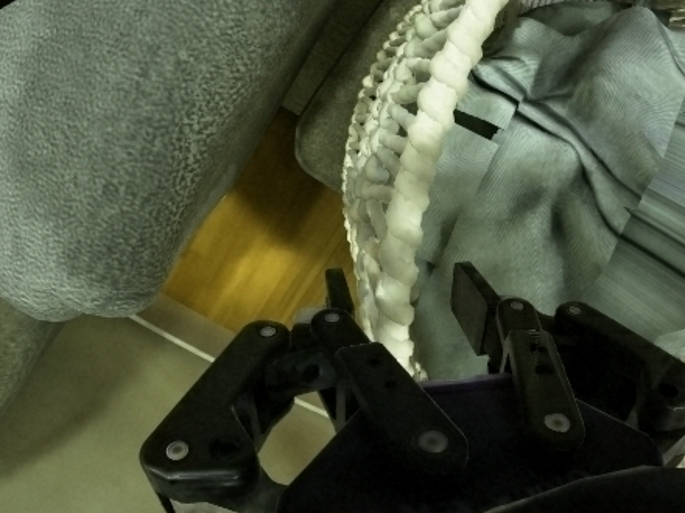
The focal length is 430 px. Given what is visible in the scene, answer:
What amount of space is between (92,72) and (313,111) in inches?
10.68

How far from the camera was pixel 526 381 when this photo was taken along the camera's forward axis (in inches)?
3.35

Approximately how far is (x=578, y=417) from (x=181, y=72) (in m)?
0.236

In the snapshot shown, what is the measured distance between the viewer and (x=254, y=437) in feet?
0.331

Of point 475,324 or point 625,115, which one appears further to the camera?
point 625,115

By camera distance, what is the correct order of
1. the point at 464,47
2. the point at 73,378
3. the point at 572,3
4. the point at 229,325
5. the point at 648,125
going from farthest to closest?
the point at 229,325, the point at 73,378, the point at 572,3, the point at 648,125, the point at 464,47

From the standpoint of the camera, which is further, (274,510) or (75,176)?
(75,176)

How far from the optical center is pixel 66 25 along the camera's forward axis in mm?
184

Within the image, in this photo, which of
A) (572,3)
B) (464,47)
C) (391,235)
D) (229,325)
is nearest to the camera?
(464,47)

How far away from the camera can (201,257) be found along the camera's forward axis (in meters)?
0.920

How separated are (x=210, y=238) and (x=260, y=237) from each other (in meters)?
0.112

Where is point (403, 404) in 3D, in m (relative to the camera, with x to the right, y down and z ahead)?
(0.012, 0.029, 0.080)

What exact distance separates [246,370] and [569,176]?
0.796 feet

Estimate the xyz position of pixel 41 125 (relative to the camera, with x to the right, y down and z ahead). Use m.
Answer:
(-0.175, -0.078, 0.198)

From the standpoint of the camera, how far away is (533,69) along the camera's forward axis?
10.90 inches

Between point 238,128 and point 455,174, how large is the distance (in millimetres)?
149

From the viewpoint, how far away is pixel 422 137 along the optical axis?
137 millimetres

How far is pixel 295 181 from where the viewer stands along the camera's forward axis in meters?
0.883

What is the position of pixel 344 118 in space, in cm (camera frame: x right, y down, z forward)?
(0.3, -15.0, 44.9)

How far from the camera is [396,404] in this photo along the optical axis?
8.0cm

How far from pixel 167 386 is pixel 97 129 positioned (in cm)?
61.6

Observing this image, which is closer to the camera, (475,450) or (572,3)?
(475,450)

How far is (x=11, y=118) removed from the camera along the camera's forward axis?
193 millimetres
